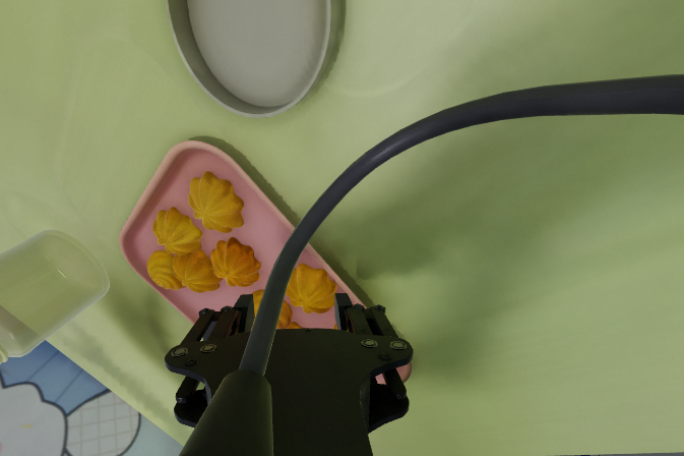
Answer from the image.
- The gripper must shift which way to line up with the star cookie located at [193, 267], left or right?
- Left.
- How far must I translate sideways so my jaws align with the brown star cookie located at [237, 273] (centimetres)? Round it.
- Left by 4 centimetres.
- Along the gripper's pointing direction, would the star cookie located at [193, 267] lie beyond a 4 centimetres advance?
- Yes.
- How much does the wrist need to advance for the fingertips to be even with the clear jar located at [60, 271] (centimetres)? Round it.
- 11 centimetres.
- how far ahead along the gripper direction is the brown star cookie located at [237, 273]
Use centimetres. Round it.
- 5 centimetres.
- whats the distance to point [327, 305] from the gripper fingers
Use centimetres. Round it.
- 5 centimetres.
